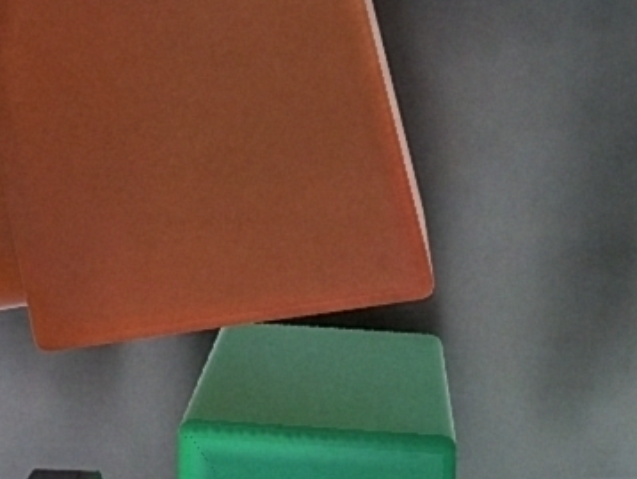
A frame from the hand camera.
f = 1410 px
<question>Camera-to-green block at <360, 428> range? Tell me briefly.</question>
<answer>Around 138 mm.</answer>
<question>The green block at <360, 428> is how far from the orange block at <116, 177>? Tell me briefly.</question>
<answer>~34 mm</answer>
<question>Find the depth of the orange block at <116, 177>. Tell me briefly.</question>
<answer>132 mm or so.</answer>
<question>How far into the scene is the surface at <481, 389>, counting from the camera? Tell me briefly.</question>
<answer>176 mm, roughly.</answer>
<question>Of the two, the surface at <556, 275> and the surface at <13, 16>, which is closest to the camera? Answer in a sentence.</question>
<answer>The surface at <13, 16> is closer.</answer>
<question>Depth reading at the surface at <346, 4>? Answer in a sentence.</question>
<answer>It's roughly 128 mm from the lens.</answer>
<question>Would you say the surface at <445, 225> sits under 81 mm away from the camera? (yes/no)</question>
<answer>no</answer>
